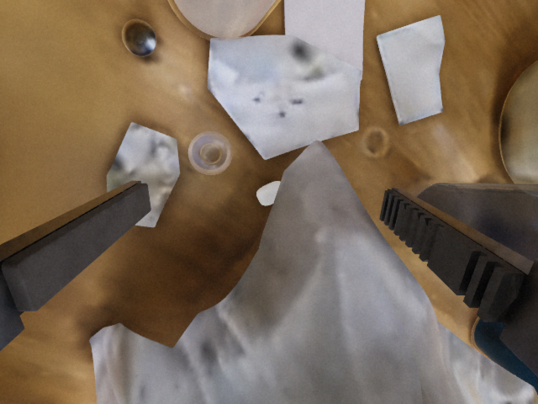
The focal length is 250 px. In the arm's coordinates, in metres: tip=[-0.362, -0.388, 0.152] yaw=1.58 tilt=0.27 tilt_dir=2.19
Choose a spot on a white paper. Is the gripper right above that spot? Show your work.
White paper: pixel (270, 80)
Spot straight below the gripper: (242, 178)
Error right in the picture ≈ 0.016 m
Error up in the picture ≈ 0.061 m
Picture right, in the arm's axes = (cos(yaw), sin(yaw)) = (cos(1.58), sin(1.58)) = (-0.009, 1.000)
Picture up, in the arm's axes = (-sin(yaw), cos(yaw)) = (-1.000, -0.009)
Move = error right * picture right + error up * picture up = 0.016 * (-0.009, 1.000) + 0.061 * (-1.000, -0.009) = (-0.061, 0.015) m
New position = tip + move = (-0.362, -0.388) + (-0.061, 0.015) = (-0.423, -0.373) m
Distance to move = sqrt((-0.061)^2 + 0.015^2) = 0.063 m
Lined up (within 0.02 m)? 0.063 >= 0.02, so no
